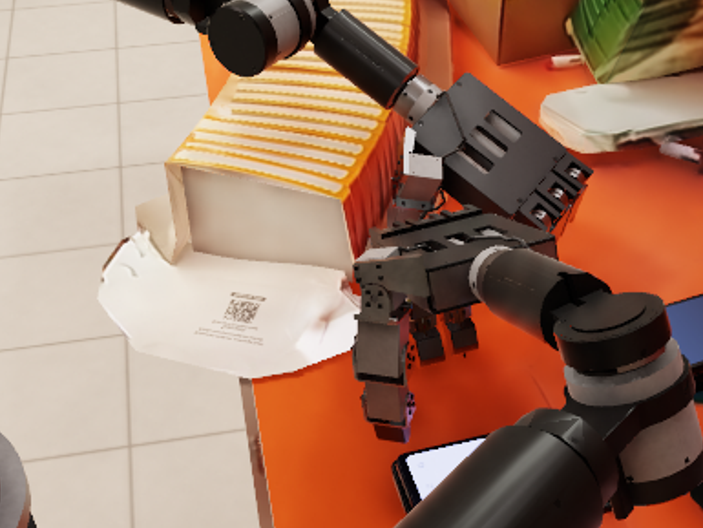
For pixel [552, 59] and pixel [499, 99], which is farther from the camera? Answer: Pixel [552, 59].
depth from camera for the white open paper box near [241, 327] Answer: 1005 millimetres.
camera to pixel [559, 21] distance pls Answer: 1379 millimetres.
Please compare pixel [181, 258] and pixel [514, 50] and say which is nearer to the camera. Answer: Pixel [181, 258].
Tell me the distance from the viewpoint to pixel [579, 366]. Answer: 579 millimetres.
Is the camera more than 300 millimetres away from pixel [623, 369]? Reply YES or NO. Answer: YES.
